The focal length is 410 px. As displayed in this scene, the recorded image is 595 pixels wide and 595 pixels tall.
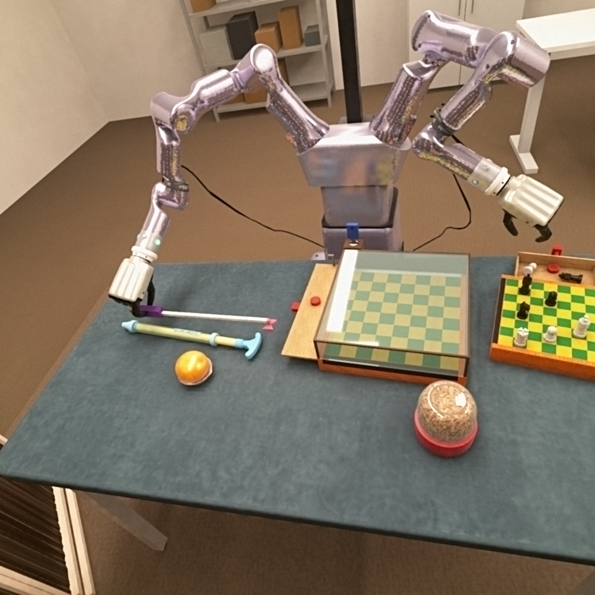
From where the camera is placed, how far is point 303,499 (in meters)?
0.739

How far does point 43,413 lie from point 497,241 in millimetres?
2165

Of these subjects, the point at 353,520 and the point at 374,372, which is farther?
the point at 374,372

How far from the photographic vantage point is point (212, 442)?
2.799 feet

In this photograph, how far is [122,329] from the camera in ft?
3.792

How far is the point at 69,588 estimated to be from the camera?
4.128 ft

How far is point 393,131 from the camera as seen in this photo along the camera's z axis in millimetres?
1040

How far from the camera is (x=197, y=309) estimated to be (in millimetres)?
1161

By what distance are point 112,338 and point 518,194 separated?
106.1 cm

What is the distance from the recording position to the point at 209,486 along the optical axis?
2.581ft

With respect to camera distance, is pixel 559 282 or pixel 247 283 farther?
pixel 247 283

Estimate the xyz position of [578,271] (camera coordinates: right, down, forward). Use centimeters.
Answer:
(68.3, -6.4, 100.3)

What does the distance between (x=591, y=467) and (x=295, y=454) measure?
0.511m

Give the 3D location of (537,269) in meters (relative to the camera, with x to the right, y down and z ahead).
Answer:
(0.600, -0.069, 1.030)

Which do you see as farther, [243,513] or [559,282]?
[559,282]

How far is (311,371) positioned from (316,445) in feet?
0.579

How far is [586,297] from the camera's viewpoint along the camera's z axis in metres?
0.896
